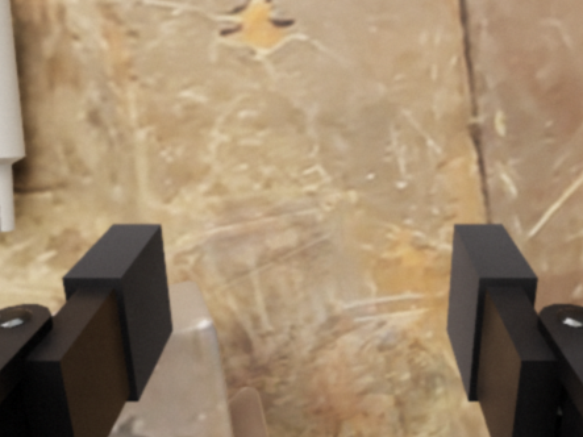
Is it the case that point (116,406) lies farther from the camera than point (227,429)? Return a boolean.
false

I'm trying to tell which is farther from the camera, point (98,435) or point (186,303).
point (186,303)

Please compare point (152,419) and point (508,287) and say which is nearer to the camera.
point (508,287)

